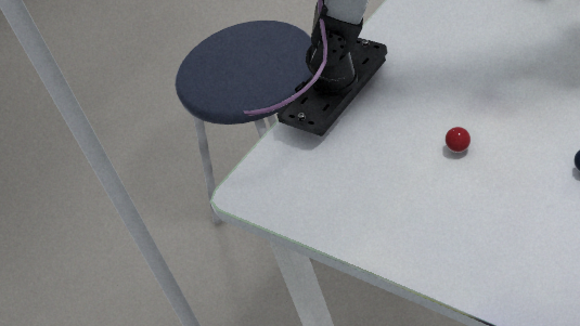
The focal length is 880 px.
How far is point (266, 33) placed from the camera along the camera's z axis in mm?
1984

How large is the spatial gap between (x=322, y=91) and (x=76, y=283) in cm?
115.7

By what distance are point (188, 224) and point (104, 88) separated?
68.9cm

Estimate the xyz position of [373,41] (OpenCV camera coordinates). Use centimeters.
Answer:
(13.0, -19.0, 136.1)

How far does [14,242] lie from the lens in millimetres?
2380

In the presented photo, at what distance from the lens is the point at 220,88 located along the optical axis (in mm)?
1886

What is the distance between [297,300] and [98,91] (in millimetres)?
1496

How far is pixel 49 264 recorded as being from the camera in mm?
2294

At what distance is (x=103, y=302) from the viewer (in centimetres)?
216.5

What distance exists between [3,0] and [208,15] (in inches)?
77.57

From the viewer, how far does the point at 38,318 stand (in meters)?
2.180

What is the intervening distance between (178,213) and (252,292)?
0.350 metres

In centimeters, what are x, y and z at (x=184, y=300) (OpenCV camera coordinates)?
(-15.6, 20.6, 135.3)

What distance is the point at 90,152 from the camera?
1113mm

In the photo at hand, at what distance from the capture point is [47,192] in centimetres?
248.5

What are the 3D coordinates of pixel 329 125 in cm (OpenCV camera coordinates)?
(5.7, -5.5, 128.3)

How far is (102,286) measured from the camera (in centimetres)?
220.1
